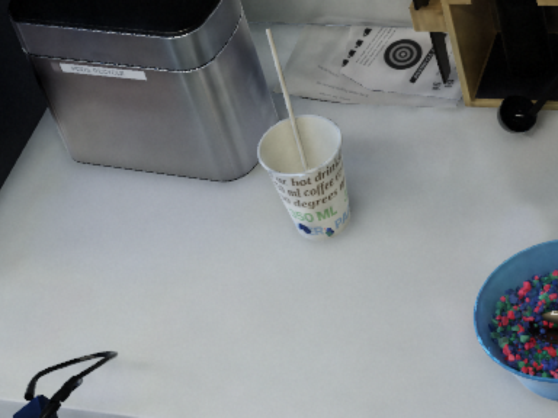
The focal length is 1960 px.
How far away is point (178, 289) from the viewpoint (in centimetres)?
204.7

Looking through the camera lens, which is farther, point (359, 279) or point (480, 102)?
point (480, 102)

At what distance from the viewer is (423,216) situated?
2.037m

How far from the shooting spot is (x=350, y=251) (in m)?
2.026

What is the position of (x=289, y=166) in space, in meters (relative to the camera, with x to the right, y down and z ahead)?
(0.011, -0.045, 2.049)

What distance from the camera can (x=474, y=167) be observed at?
2.070 metres

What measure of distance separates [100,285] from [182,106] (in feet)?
0.682

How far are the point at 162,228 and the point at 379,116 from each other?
0.888 feet

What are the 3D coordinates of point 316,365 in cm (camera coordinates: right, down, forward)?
(3.6, 15.3, 192.9)

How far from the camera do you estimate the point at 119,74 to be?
207.7 cm

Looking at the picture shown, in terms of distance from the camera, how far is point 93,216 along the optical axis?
7.079 ft

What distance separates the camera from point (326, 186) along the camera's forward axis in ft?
6.517

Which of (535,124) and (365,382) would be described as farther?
(535,124)

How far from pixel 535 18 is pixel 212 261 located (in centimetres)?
42.7

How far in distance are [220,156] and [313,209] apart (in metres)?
0.159

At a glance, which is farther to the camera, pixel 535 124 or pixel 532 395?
pixel 535 124

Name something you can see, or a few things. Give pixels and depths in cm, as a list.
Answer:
- black coffee scoop (516, 121): 209.8 cm
- paper cup (324, 180): 198.0 cm
- leaflet (321, 42): 227.2 cm

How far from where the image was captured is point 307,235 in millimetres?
2049
